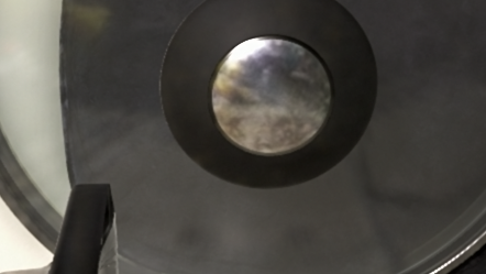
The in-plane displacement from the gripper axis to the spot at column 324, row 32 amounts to 3 mm to the right and 22 mm up.
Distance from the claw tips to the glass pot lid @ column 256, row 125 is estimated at 44 mm.
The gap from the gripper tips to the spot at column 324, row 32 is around 52 mm.
